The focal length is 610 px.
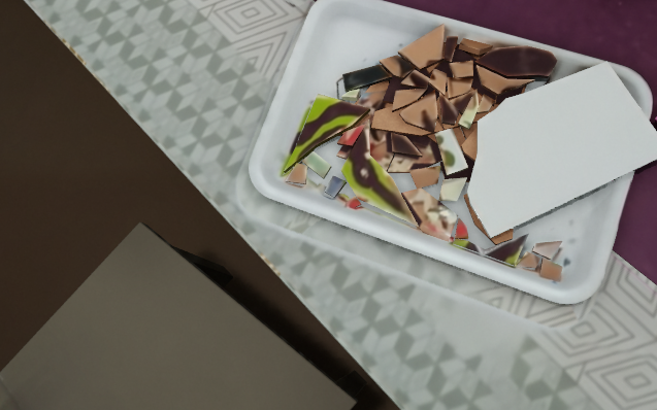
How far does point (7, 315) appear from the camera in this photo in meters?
1.327

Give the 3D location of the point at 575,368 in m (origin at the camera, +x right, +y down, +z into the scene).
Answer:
(0.187, 0.124, 0.473)

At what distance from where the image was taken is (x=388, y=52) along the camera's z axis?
0.541 meters

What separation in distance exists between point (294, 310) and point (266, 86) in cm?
77.1

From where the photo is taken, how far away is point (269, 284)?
1.271 meters

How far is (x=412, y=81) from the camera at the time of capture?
517 millimetres

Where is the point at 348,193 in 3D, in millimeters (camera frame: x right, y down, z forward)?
(17, -10, 520)

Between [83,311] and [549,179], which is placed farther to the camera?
[83,311]

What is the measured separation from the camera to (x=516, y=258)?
487 mm

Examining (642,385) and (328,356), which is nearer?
(642,385)

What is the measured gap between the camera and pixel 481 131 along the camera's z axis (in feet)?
1.639

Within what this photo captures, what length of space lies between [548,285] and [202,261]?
2.506 feet

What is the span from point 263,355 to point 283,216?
349mm

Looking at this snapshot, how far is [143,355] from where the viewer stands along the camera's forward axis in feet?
2.740

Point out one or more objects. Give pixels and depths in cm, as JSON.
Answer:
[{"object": "loose tile shard", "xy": [318, 163], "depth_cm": 52.4}, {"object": "white foam tray", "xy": [373, 25], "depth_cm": 54.6}]

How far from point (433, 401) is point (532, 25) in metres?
0.327

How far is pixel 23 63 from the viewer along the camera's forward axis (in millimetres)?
1459

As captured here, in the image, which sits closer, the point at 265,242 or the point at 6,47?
the point at 265,242
